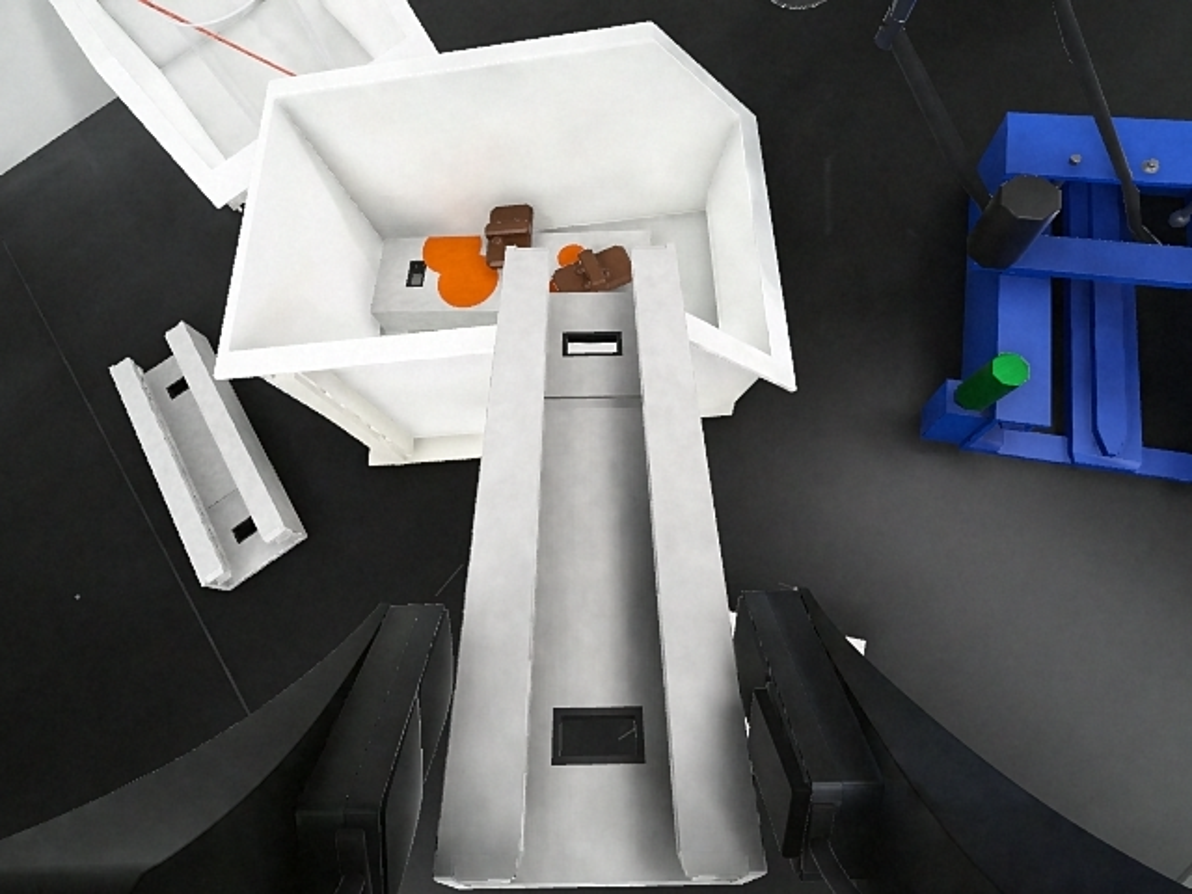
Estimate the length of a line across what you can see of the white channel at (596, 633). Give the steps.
Physical size ≈ 14.6 cm
Opposite edges: (592, 292), (599, 886)
Size in pixels = √((599 - 592)² + (886 - 292)²) = 594 px
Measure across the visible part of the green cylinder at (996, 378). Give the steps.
Physical size ≈ 3.0 cm
Opposite edges: (962, 406), (1022, 359)
Size in pixels = √((1022 - 962)² + (406 - 359)²) = 76 px
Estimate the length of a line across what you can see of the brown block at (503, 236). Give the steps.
Physical size ≈ 2.5 cm
Opposite edges: (486, 238), (532, 235)
Size in pixels = √((532 - 486)² + (238 - 235)²) = 46 px
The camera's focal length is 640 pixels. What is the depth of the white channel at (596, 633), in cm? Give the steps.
Distance = focal length · physical size / size in pixels = 640 · 14.6 / 594 = 15.7 cm
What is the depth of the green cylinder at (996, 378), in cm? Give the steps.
Distance = focal length · physical size / size in pixels = 640 · 3.0 / 76 = 25.3 cm
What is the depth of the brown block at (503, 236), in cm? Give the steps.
Distance = focal length · physical size / size in pixels = 640 · 2.5 / 46 = 34.8 cm
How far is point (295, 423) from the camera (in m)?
0.359
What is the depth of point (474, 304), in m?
0.340
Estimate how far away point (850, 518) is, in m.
0.300
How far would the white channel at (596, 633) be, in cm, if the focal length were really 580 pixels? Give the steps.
Distance = focal length · physical size / size in pixels = 580 · 14.6 / 594 = 14.3 cm
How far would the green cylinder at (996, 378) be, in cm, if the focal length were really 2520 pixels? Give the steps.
Distance = focal length · physical size / size in pixels = 2520 · 3.0 / 76 = 99.5 cm
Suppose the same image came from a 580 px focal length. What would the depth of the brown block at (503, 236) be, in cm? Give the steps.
Distance = focal length · physical size / size in pixels = 580 · 2.5 / 46 = 31.5 cm
